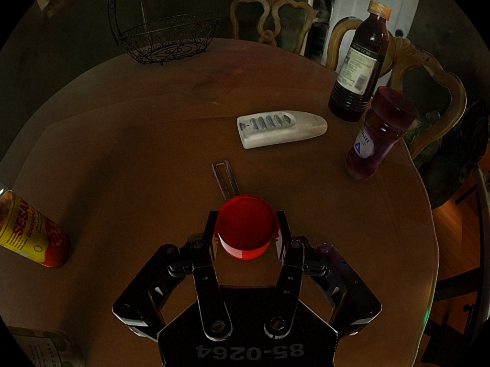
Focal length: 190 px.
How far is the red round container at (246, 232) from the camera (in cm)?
15.8
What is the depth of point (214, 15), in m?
1.274
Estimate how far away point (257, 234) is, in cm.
14.6
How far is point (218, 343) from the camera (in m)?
0.061
